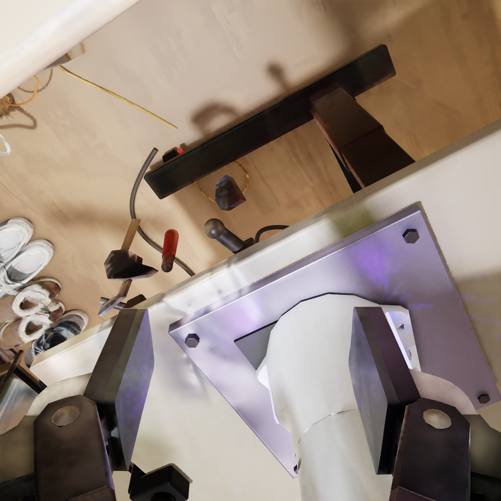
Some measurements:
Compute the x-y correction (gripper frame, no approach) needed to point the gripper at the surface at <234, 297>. You'd move 1.8 centimeters to the left and 19.2 centimeters down.
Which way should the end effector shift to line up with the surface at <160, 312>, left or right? For the surface at <160, 312>, it's left.
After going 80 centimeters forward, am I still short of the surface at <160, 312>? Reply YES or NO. NO.
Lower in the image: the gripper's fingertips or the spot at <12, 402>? In the image, the spot at <12, 402> appears lower than the gripper's fingertips.
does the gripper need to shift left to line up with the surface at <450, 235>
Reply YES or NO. NO.
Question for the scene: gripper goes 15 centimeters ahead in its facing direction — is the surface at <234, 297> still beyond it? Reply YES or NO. YES.
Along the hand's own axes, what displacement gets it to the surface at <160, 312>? The TCP reaches the surface at <160, 312> after a tool-frame translation of 10.2 centimeters to the left, 21.8 centimeters down and 32.9 centimeters forward.
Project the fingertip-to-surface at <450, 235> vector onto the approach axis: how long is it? 33.5 centimeters or so.
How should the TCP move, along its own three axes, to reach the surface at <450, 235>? In gripper coordinates, the offset from the fingertips to the surface at <450, 235> is 21.0 centimeters to the right, 12.5 centimeters down and 33.5 centimeters forward.
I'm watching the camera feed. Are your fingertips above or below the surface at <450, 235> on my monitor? The fingertips appear below the surface at <450, 235> in the image.
